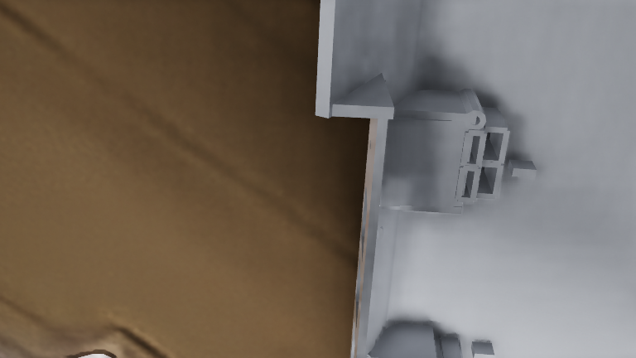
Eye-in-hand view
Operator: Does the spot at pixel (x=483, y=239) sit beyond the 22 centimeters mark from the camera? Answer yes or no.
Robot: No.
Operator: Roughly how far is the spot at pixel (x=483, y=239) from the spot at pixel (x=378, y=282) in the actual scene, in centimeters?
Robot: 2.8 centimeters.
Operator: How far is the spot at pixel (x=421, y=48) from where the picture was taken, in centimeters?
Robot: 13.7 centimeters.
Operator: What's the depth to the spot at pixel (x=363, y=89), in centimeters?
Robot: 11.1 centimeters.
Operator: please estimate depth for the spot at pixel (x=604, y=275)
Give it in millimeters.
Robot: 159 millimeters.
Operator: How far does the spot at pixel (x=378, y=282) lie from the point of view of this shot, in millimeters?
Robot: 151 millimeters.
